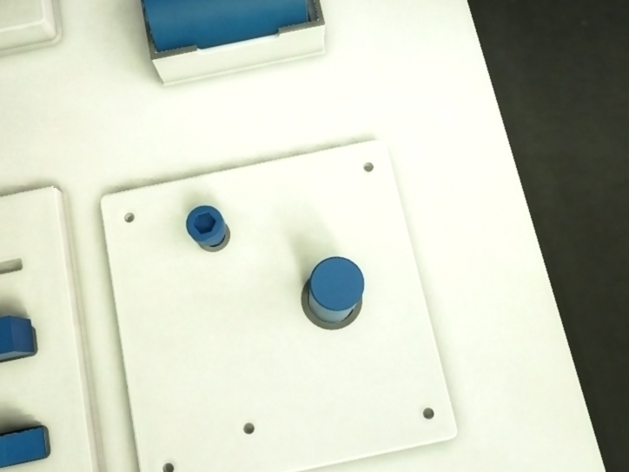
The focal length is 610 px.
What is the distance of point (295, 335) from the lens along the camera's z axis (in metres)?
0.215

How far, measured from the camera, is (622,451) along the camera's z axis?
22.3 centimetres

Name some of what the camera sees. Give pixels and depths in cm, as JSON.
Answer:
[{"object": "small blue block", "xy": [3, 455], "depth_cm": 18.9}, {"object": "small blue bolt", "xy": [200, 225], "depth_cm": 20.9}]

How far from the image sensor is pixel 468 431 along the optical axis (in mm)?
217

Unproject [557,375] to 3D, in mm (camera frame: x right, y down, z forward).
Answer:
(87, 50, 222)

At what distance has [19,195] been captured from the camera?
22.5 cm

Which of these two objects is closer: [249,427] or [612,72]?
[249,427]

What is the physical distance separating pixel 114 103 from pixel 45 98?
0.092 ft

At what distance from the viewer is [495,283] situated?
0.751ft

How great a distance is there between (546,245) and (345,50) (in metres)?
0.110

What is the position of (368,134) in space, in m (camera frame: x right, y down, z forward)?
(0.021, -0.040, 0.241)

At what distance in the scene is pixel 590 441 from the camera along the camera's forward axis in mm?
217

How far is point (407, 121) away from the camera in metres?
0.242

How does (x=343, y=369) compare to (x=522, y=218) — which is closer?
(x=343, y=369)

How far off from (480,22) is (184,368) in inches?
7.22

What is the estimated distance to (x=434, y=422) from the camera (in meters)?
0.209

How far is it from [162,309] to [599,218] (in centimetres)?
17.0

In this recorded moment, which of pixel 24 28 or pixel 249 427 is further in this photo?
pixel 24 28
